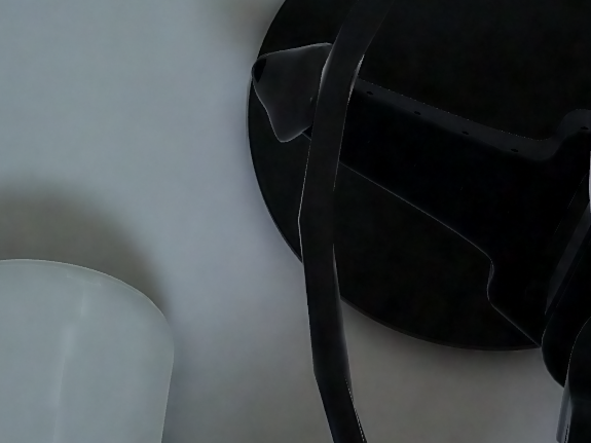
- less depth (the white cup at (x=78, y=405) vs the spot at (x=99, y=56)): the white cup at (x=78, y=405)
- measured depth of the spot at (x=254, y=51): 417 mm
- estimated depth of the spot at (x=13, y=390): 326 mm
